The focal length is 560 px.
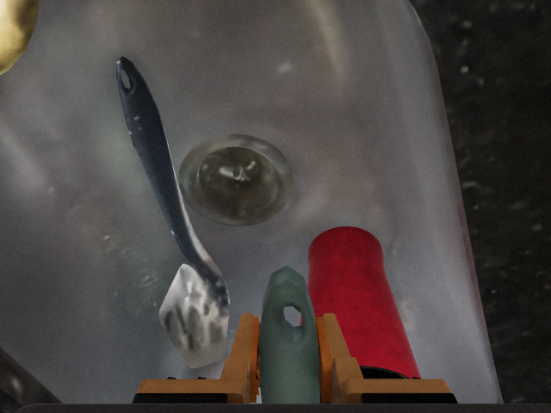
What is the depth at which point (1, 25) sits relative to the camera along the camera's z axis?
133mm

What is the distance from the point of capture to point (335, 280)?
388 mm

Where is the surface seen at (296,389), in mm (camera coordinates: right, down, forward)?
(7, 62, 188)

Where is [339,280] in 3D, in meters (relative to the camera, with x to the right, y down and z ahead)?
(0.045, 0.051, 0.388)

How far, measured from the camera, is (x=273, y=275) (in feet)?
0.574

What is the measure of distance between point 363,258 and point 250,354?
0.243 meters

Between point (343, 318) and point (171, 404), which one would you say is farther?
point (343, 318)

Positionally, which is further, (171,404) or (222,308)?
(222,308)

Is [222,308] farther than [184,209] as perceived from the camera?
Yes

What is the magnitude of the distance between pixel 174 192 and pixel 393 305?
0.173 meters

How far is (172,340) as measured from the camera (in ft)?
1.517

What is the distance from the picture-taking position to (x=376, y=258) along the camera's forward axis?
0.420m

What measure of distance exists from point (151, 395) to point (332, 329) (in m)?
0.075

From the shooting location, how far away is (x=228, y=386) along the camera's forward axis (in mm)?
142

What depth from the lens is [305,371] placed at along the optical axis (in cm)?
18.6

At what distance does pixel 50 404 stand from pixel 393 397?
8.2cm

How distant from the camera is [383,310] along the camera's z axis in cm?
36.7
